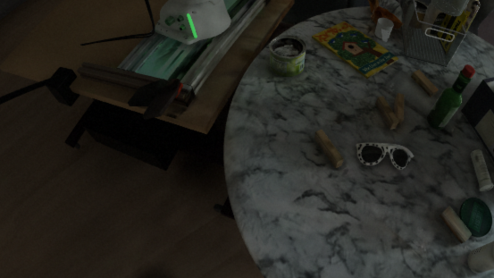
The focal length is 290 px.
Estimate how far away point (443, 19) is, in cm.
69.9
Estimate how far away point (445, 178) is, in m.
0.553
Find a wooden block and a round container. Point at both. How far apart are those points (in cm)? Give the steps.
Wooden block: pixel (335, 157), depth ≈ 53.6 cm
Round container: pixel (297, 63), depth ≈ 62.4 cm
Offset across the image ≈ 22.9 cm
Depth offset = 62.4 - 53.6 = 8.8 cm
Distance = √(offset across the image² + depth offset²) = √(22.9² + 8.8²) = 24.5 cm
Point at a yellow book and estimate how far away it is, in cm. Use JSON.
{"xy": [376, 54], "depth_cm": 69.5}
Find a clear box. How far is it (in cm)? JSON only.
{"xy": [425, 49], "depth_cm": 67.2}
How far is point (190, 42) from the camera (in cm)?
67.8
